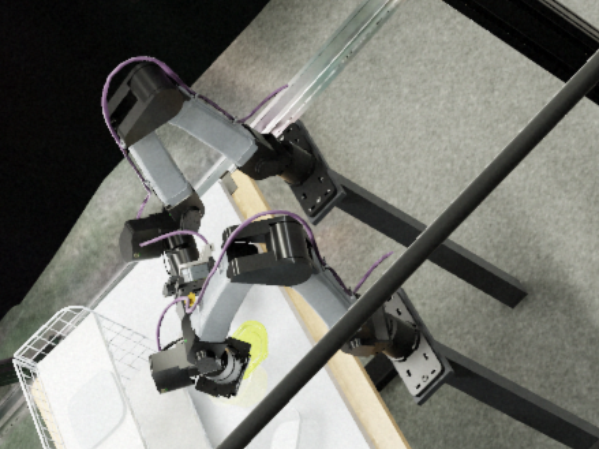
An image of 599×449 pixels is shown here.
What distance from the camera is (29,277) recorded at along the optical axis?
5.805 m

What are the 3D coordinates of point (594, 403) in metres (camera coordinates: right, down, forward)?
(0.543, 0.329, 4.903)

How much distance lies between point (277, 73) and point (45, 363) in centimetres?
135.1

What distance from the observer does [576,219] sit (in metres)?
5.091

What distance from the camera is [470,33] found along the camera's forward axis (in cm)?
545.9

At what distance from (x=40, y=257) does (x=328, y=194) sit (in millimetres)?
1325

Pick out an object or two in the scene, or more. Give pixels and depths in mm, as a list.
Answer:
- white wire rack [160,445]: 4654 mm

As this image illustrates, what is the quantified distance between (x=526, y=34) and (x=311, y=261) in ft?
3.847

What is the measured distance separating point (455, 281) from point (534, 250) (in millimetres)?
192

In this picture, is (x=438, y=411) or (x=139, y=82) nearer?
(x=139, y=82)

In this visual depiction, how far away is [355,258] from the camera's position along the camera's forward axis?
5.444m

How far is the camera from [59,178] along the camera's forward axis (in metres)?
5.660

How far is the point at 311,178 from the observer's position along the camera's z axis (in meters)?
4.655

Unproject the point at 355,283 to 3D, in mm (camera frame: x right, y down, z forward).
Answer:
(114, 119, 5419)

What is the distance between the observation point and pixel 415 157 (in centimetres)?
543.4

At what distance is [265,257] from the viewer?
13.327 ft

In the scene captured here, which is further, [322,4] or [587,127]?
[322,4]

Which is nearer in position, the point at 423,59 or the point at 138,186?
the point at 423,59
